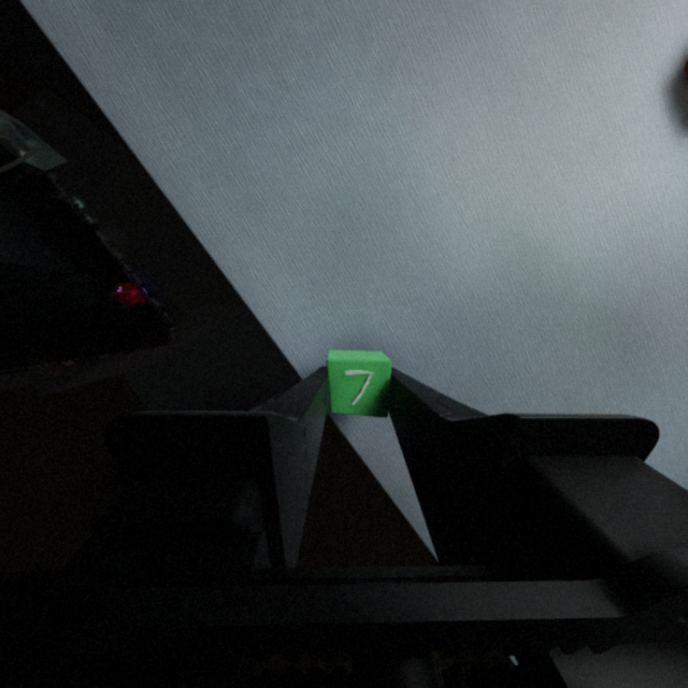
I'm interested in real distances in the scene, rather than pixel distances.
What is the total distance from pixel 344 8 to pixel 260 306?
0.157 m

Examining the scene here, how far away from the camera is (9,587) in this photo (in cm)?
3.4

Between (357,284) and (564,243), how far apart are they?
0.127 metres

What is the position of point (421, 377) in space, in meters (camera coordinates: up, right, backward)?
(-0.022, 0.051, -0.137)

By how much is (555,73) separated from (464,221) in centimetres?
8.6

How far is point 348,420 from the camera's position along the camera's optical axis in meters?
0.140

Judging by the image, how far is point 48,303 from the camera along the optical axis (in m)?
0.322

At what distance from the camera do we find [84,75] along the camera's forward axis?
4.25 inches

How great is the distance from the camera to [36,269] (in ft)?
0.856

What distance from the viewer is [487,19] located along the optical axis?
109mm

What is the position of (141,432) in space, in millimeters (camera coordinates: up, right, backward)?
(-15, -35, -36)

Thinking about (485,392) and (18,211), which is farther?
(18,211)

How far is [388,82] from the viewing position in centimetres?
11.2

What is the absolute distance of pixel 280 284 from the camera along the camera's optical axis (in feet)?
0.413

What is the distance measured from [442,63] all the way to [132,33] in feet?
0.520

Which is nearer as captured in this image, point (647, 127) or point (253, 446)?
point (253, 446)

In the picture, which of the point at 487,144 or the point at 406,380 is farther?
the point at 487,144
